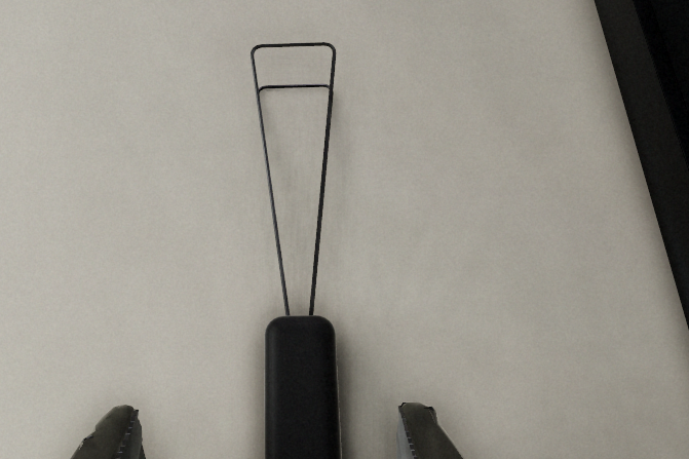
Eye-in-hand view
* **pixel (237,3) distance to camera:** 160 millimetres
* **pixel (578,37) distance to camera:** 150 millimetres
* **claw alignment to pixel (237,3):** left: 9 millimetres, then up: 42 millimetres
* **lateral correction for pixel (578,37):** right
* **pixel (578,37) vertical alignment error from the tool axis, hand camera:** up: 38 millimetres
